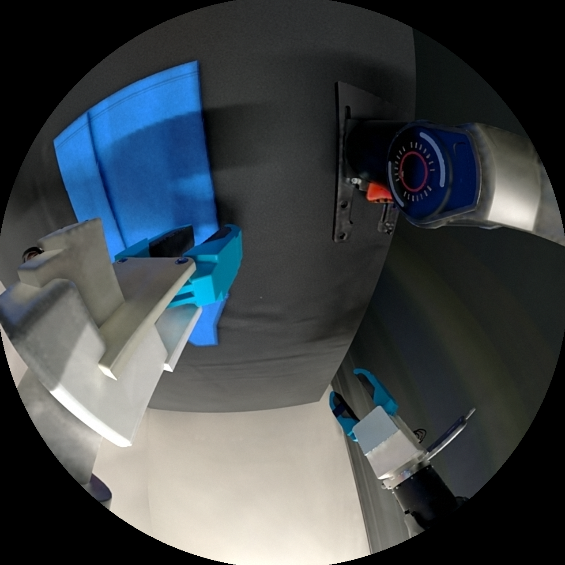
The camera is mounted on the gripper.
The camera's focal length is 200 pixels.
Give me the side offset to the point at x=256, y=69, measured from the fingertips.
Right 5.1 cm
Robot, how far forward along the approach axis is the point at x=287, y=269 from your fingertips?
6.1 cm
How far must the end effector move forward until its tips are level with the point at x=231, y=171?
2.7 cm
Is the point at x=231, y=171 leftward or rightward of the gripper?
Right
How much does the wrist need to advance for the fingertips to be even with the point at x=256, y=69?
1.5 cm
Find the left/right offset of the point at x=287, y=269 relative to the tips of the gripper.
Right 8.1 cm
